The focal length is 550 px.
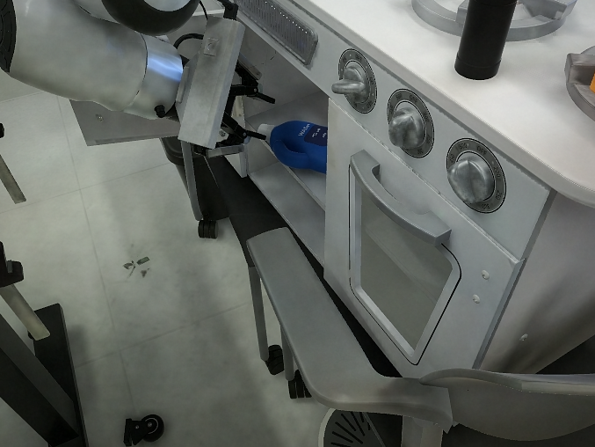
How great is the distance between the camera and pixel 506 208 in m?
0.39

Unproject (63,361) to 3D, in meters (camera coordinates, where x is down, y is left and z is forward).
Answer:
(0.292, 0.497, 1.153)

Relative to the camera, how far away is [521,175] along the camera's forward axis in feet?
1.21

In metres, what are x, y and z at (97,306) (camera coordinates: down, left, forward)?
(0.206, 0.495, 1.348)

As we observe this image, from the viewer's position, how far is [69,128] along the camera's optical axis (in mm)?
1859

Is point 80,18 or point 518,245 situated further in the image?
point 80,18

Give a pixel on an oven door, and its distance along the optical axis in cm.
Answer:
(432, 260), 51.9 cm

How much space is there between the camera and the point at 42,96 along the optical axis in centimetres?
199.7

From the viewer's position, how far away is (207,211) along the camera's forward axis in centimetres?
148.9

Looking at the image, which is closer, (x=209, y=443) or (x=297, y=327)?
(x=297, y=327)

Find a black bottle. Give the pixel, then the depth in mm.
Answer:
[492,20], 374 mm

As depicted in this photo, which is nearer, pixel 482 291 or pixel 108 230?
pixel 482 291

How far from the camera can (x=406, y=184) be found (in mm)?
491

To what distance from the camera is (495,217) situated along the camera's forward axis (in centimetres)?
40.8

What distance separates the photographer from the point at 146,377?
1215mm

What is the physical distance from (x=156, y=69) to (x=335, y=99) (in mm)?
189

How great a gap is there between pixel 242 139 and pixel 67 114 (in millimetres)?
1424

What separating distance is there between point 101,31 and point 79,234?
3.618 ft

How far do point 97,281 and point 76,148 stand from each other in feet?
1.92

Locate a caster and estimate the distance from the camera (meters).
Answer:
[154,430], 1.107 meters

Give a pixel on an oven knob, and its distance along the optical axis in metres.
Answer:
(402, 126), 0.438 metres
